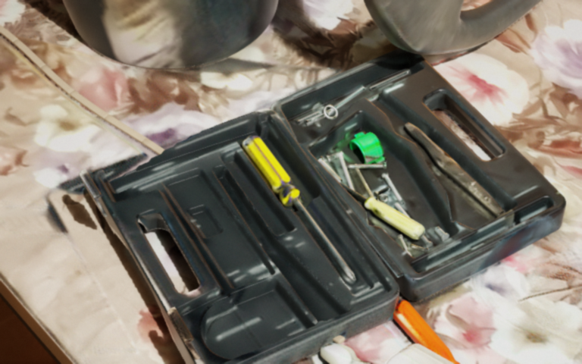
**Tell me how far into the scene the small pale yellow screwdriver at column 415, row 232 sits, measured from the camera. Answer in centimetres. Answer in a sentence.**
The distance between the camera and the small pale yellow screwdriver at column 415, row 232 comes out to 110.0 centimetres.

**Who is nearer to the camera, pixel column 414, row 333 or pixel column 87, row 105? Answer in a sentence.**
Between pixel column 414, row 333 and pixel column 87, row 105, the lens is nearest to pixel column 414, row 333.

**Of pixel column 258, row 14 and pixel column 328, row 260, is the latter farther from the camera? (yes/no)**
No

